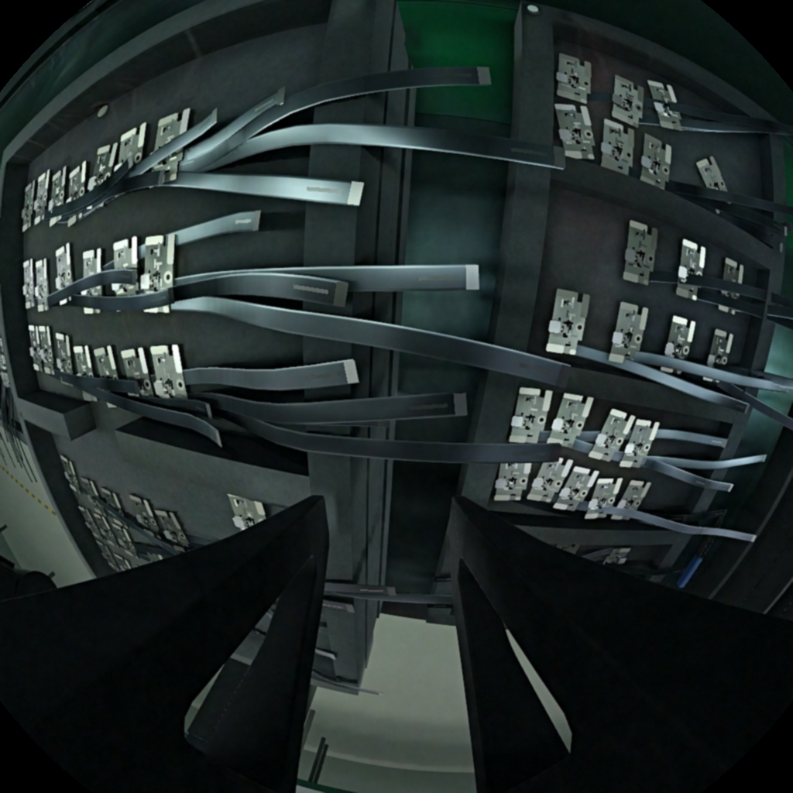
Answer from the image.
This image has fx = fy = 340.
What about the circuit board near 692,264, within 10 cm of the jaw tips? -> No
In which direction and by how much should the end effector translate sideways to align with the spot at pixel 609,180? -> That's 11.7 cm to the right.
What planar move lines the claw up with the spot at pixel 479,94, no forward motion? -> It needs 5.4 cm to the right and 18.3 cm up.
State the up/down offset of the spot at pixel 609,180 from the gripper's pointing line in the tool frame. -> Around 12.1 cm up, I think.
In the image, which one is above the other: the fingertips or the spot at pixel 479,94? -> The spot at pixel 479,94 appears above the fingertips in the image.
